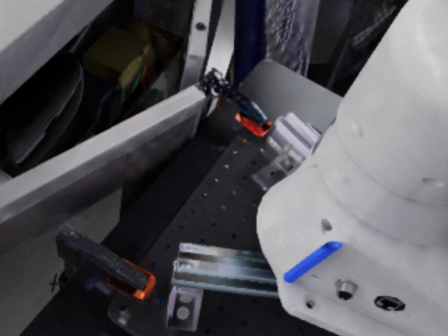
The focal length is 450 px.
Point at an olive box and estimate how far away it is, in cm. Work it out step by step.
Pixel: (129, 65)
Edges: (97, 39), (142, 78)
Apparent size = √((142 − 97)² + (78 − 39)²) = 60 px
True size ≈ 11.7 cm
Depth = focal length × true size / apparent size = 450 × 11.7 / 60 = 87.8 cm
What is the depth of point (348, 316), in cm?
38.1
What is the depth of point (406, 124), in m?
0.260
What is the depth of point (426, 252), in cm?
32.2
